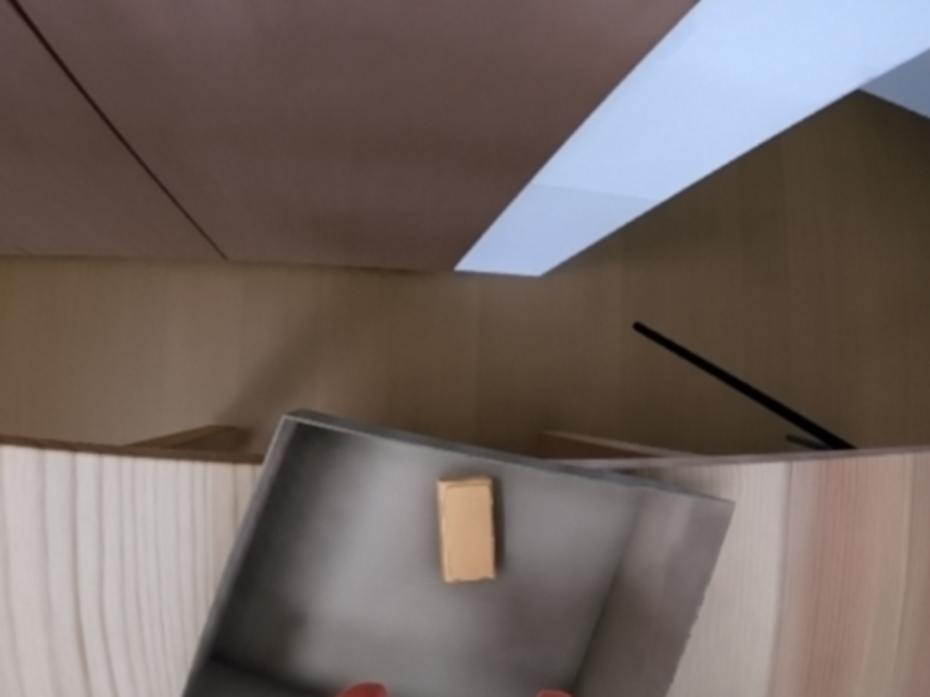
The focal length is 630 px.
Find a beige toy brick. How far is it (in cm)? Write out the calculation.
Position in the image: (460, 530)
Edges: (439, 529), (494, 527)
Span in the image = √((494 - 439)² + (529 - 527)²) = 55 px
True span ≈ 1.7 cm
Depth = focal length × true span / span in the image = 630 × 1.7 / 55 = 19.5 cm
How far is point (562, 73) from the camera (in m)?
0.315
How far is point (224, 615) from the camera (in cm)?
17.5
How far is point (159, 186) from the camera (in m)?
0.477
